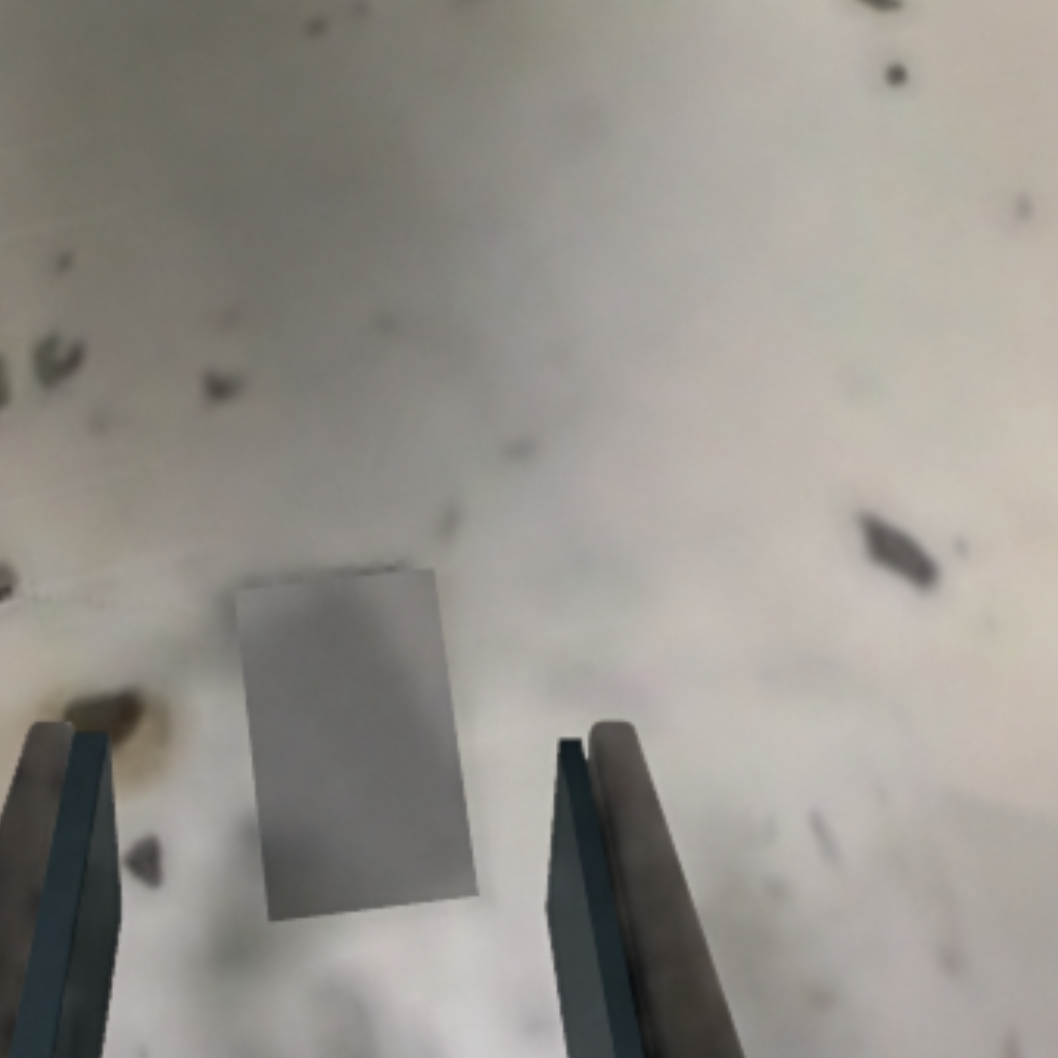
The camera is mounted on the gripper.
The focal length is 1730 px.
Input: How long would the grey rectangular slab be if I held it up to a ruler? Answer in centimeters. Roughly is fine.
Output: 3 cm, roughly.
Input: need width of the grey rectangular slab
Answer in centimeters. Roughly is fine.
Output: I'd put it at 2 cm.
